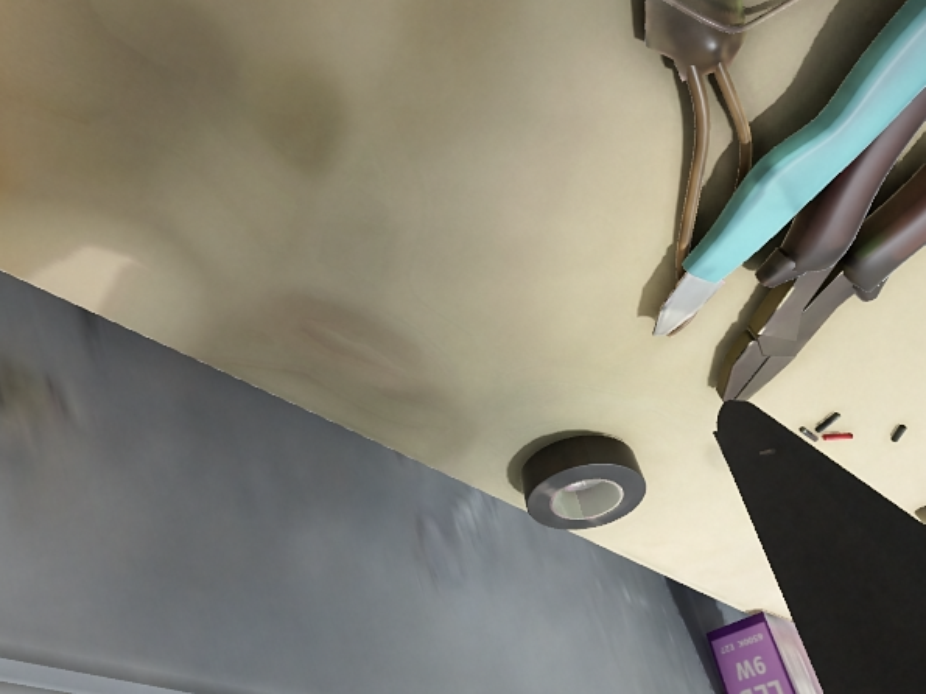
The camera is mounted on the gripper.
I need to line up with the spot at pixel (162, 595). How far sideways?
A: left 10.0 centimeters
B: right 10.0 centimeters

A

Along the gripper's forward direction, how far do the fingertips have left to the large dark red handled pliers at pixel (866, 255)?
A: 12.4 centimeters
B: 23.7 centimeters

A

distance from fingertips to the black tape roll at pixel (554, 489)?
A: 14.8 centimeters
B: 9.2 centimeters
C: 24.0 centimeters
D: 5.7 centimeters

C

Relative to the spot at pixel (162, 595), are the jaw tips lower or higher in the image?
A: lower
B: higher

B

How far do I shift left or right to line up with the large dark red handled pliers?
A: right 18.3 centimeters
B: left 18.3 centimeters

A

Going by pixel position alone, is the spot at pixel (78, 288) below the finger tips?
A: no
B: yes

A

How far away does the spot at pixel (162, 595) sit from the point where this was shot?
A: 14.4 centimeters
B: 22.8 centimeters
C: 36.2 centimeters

B

